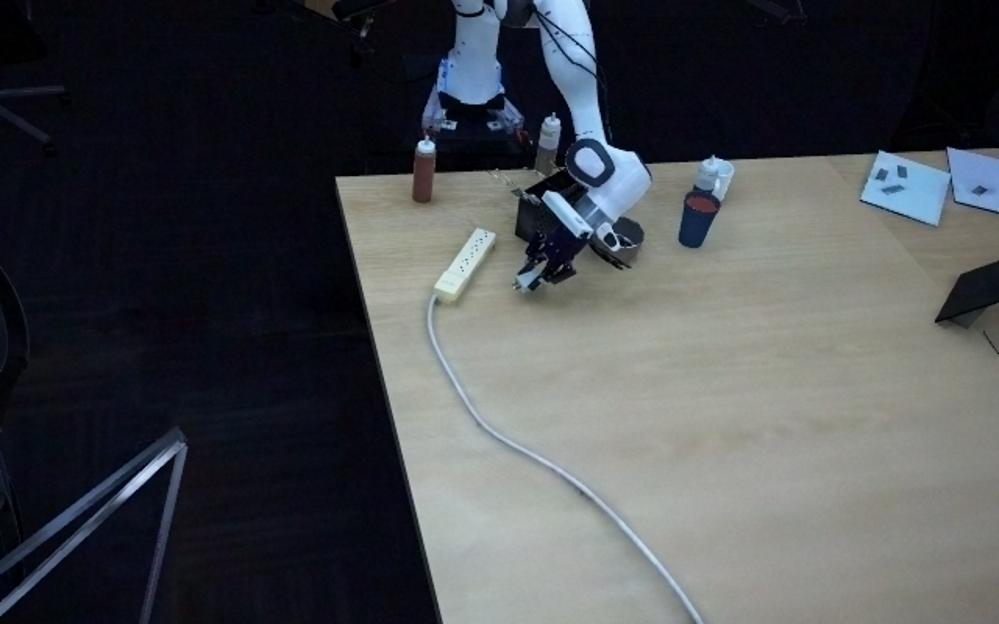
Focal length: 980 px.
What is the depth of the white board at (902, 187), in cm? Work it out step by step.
Actual size ≈ 20.4 cm
Opposite edges: (869, 176), (944, 201)
Size in pixels = √((944 − 869)² + (201 − 176)²) = 79 px
Distance from the camera = focal length × actual size / size in pixels = 980 × 20.4 / 79 = 253.1 cm
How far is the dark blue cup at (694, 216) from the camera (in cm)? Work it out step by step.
Actual size ≈ 13.6 cm
Opposite edges: (682, 243), (707, 191)
Size in pixels = √((707 − 682)² + (243 − 191)²) = 58 px
Distance from the camera = focal length × actual size / size in pixels = 980 × 13.6 / 58 = 229.8 cm
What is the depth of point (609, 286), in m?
2.210
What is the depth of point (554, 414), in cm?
189.3
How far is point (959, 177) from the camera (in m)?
2.760
